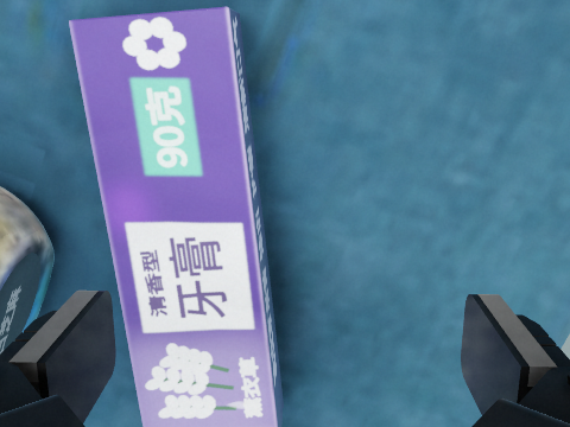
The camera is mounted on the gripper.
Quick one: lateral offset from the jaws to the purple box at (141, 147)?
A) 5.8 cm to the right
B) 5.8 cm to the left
B)
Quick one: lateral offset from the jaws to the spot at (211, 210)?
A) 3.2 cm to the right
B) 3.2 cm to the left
B)
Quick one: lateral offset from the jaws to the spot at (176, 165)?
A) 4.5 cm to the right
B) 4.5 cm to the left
B)
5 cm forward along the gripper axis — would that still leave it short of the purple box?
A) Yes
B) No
A)
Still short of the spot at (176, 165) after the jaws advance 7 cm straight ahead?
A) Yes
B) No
A)
